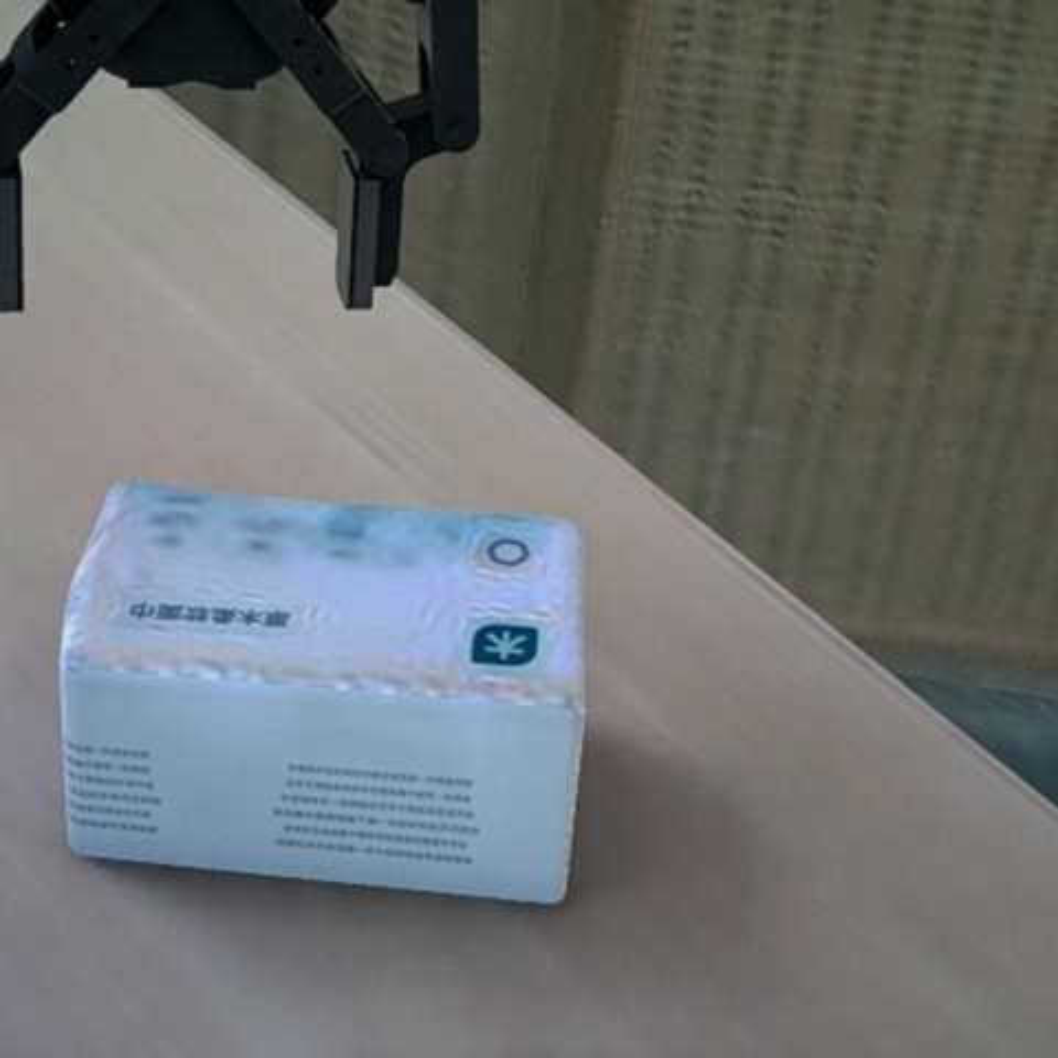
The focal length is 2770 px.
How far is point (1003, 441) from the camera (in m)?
1.902
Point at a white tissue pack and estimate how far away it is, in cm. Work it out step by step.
Location: (186, 728)
Edge pixels: (59, 666), (583, 713)
Size in the image = sqrt((583 - 59)^2 + (713 - 666)^2) = 526 px
Physical size: about 14.5 cm
Distance from the camera = focal length * physical size / size in the image = 2770 * 14.5 / 526 = 76.4 cm
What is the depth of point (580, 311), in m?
1.898
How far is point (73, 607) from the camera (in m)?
0.784
